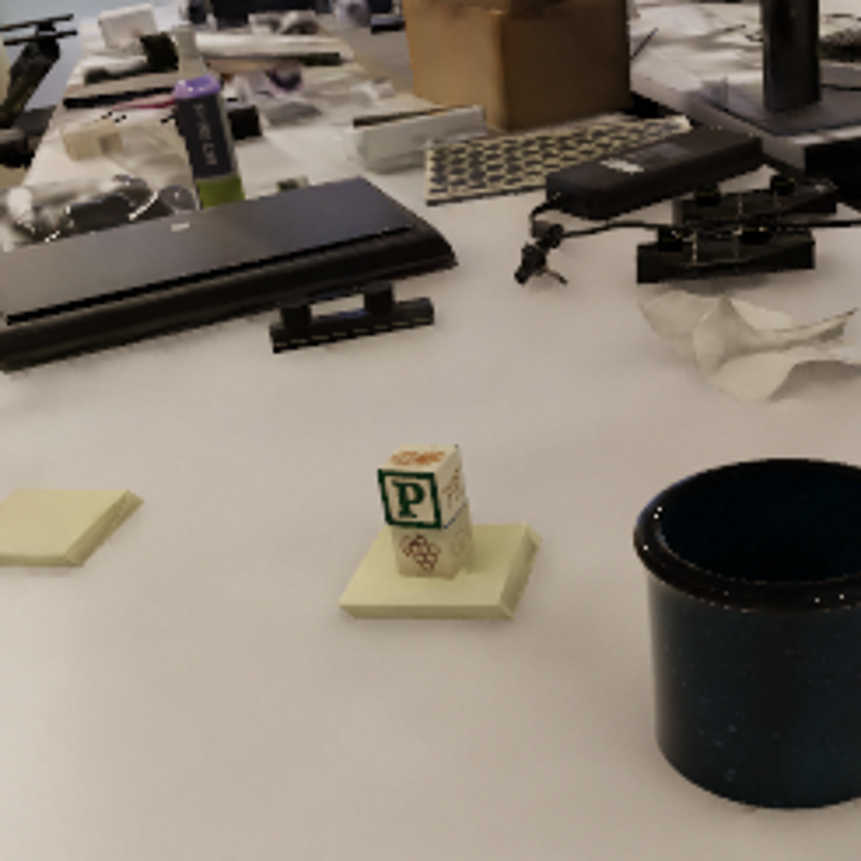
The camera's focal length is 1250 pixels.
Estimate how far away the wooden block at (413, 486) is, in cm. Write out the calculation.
Actual span ≈ 4.1 cm
Edges: (378, 486), (464, 486)
Apparent span = 464 - 378 = 86 px
Distance = focal length · actual span / apparent span = 1250 · 4.1 / 86 = 59.6 cm
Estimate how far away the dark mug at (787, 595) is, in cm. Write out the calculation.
Actual span ≈ 13.1 cm
Edges: (787, 459), (787, 808)
Apparent span = 808 - 459 = 349 px
Distance = focal length · actual span / apparent span = 1250 · 13.1 / 349 = 46.9 cm
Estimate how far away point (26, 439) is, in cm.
85.6
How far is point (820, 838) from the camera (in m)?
0.438
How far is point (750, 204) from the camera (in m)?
1.038
